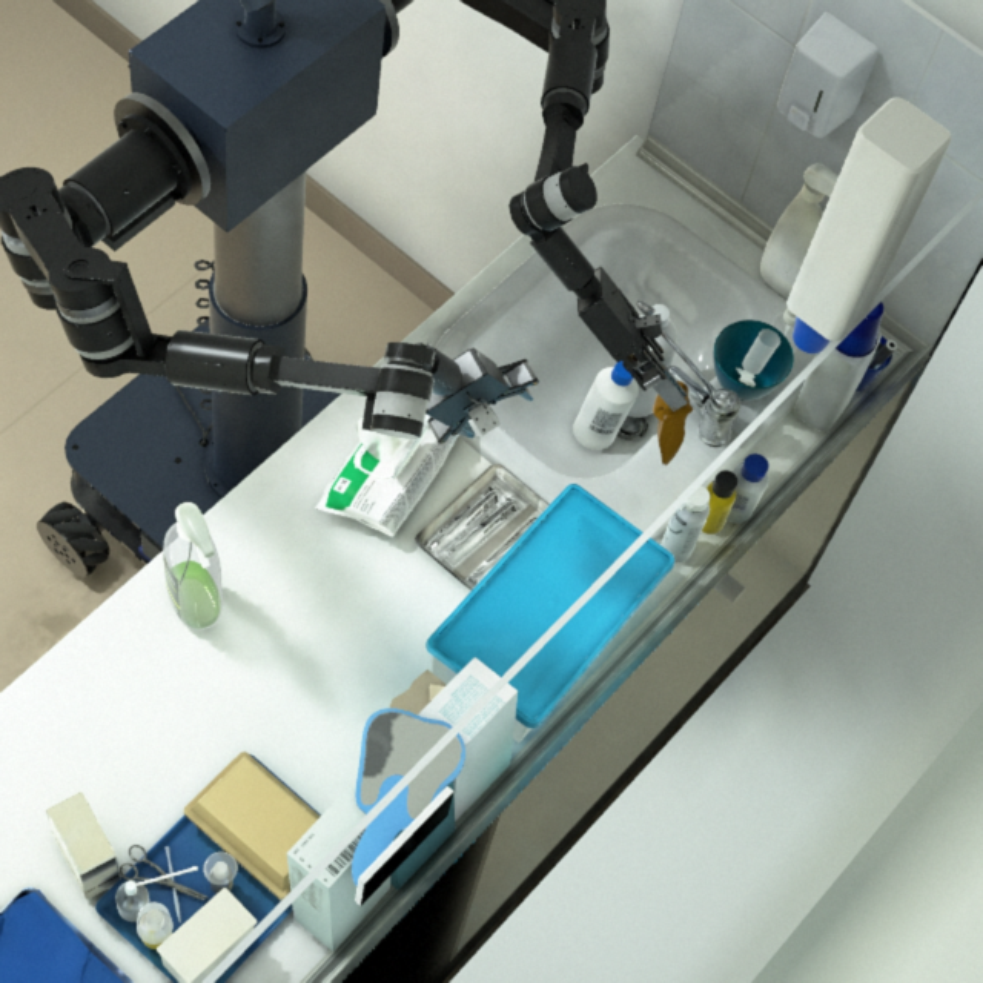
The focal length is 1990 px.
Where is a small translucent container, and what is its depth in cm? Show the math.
Position in the image: (160, 930)
Endpoints: (139, 936), (168, 911)
Size in pixels = √((168 − 139)² + (936 − 911)²) = 38 px
True size ≈ 5.0 cm
Distance from the camera = focal length × true size / size in pixels = 1990 × 5.0 / 38 = 261.8 cm
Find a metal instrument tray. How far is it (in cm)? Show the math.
Position in the image: (524, 495)
Endpoints: (454, 498), (502, 541)
Size in pixels = √((502 − 454)² + (541 − 498)²) = 64 px
True size ≈ 9.5 cm
Distance from the camera = focal length × true size / size in pixels = 1990 × 9.5 / 64 = 295.4 cm
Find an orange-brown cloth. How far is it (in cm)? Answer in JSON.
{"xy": [670, 423], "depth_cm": 278.3}
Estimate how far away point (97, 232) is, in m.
2.558
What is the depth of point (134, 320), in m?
2.324
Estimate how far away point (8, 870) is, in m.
2.621
